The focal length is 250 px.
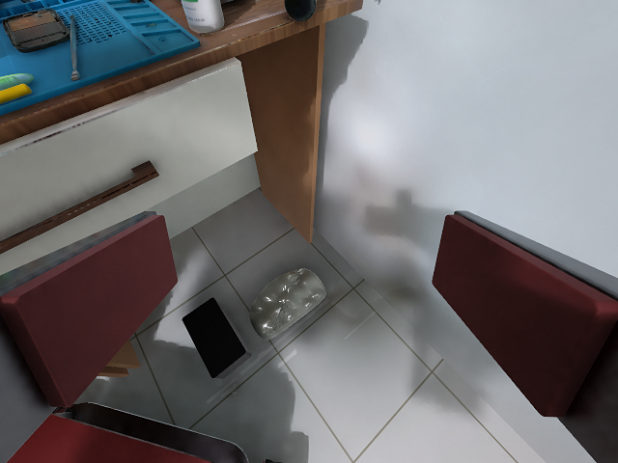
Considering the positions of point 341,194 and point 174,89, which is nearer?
point 174,89

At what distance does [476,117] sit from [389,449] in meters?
0.887

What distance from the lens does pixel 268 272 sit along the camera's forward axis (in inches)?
40.39

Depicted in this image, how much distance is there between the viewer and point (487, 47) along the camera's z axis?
0.337 m

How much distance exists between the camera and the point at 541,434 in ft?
2.287

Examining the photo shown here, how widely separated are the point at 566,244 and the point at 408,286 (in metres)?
0.439

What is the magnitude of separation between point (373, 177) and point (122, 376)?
3.271 ft

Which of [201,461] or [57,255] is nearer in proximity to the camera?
[57,255]

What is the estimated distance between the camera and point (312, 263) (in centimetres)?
105.1

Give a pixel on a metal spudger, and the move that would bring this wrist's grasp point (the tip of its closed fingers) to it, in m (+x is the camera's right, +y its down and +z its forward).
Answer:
(73,76), offset (-0.230, -0.158, 0.162)

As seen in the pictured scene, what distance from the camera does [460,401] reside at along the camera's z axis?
0.820 meters

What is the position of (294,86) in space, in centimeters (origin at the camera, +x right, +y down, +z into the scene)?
(-3.4, -32.8, 57.4)

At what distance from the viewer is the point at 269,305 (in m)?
0.905

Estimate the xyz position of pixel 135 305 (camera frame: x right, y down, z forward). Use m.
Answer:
(-0.043, 0.018, 0.061)

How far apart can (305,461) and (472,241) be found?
37.05 inches

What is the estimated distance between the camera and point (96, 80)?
24.3 cm

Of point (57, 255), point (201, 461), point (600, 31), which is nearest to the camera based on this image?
point (57, 255)

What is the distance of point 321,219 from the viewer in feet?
3.386
